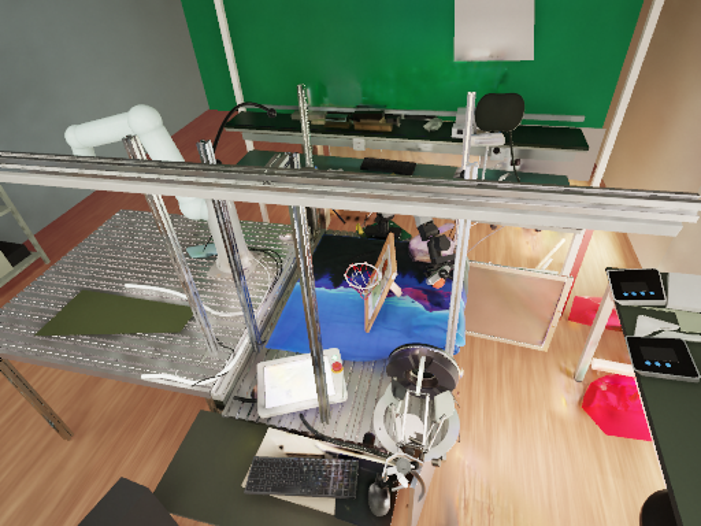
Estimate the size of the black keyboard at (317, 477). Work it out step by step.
Physical size: about 34.2 cm
Endpoints: (249, 474), (357, 479)
Apparent size = sqrt((357 - 249)^2 + (479 - 474)^2) = 108 px
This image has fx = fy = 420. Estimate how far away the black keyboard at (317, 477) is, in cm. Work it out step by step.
Depth = focal length * physical size / apparent size = 420 * 34.2 / 108 = 133.0 cm
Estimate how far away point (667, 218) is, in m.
0.66
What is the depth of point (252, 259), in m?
2.05
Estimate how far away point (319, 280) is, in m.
2.06
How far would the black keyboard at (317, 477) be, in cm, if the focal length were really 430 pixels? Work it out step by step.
Depth = focal length * physical size / apparent size = 430 * 34.2 / 108 = 136.2 cm
